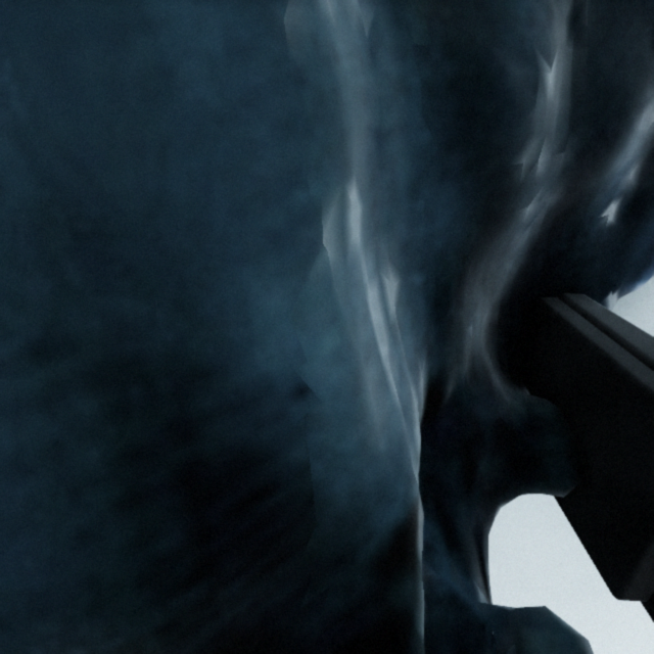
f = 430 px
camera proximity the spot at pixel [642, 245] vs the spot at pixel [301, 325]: The spot at pixel [301, 325].
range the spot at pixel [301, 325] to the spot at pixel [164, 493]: 0.010 metres.
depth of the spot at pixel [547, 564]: 0.128 metres.
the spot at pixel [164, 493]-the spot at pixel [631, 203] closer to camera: The spot at pixel [164, 493].
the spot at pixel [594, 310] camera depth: 0.060 metres.
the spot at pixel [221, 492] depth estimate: 0.020 metres.
